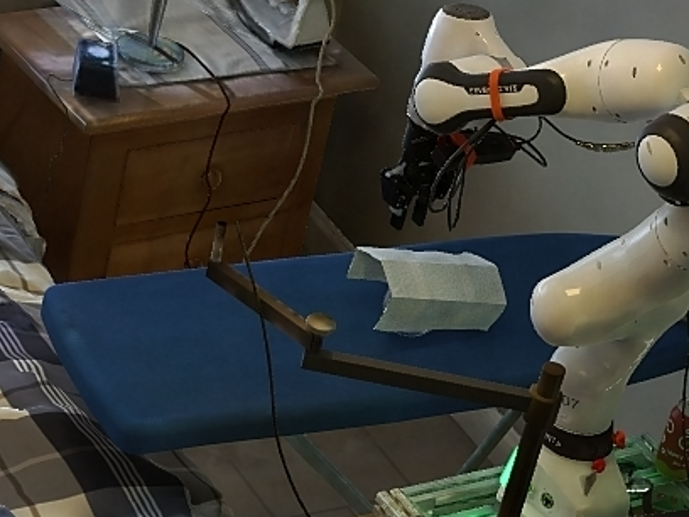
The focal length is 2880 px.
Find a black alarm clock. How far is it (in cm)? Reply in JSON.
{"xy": [103, 56], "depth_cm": 512.7}
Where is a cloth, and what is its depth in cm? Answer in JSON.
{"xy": [412, 303], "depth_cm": 424.3}
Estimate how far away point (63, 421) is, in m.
4.213
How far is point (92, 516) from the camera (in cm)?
413.9
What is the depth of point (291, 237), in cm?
564.0
